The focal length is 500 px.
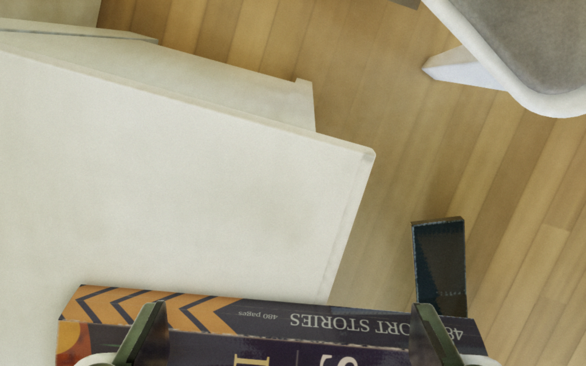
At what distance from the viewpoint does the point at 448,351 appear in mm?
143

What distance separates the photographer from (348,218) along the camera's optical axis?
22.8cm

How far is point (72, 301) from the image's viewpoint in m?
0.228

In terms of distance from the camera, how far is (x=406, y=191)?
0.874m

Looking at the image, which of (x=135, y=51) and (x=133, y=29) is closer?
(x=135, y=51)

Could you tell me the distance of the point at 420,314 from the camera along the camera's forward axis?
163 millimetres

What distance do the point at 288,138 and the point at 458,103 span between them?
684 mm

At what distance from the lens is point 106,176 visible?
22.5 centimetres

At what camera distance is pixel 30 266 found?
0.781 ft

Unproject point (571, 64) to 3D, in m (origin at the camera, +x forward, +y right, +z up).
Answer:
(0.347, 0.194, 0.083)

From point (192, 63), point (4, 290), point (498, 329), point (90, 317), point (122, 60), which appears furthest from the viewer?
point (498, 329)

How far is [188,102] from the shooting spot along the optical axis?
21.6cm

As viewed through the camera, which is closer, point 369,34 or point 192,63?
point 192,63

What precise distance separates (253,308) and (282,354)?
26 mm

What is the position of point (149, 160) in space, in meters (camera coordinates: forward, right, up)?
(0.223, -0.064, 0.010)

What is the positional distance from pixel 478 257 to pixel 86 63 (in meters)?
0.761

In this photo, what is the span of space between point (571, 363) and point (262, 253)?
95.3 cm
